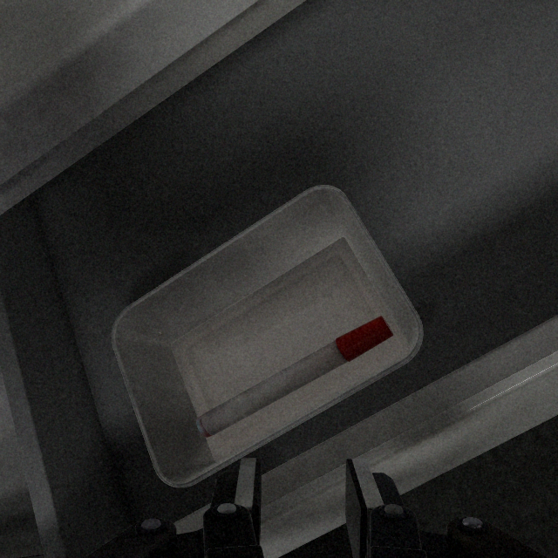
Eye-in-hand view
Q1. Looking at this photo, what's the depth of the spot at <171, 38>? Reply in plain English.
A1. Its depth is about 28.6 centimetres.

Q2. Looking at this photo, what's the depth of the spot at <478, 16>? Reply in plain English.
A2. Its depth is about 41.8 centimetres.

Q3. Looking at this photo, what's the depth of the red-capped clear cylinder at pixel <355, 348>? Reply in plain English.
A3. Its depth is about 36.6 centimetres.

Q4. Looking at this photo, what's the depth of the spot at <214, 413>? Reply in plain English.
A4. Its depth is about 38.7 centimetres.

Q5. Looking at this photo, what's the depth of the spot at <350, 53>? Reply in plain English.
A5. Its depth is about 44.8 centimetres.

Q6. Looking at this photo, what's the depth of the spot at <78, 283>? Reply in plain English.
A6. Its depth is about 48.1 centimetres.

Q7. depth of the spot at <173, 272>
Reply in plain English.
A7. About 45.1 centimetres.

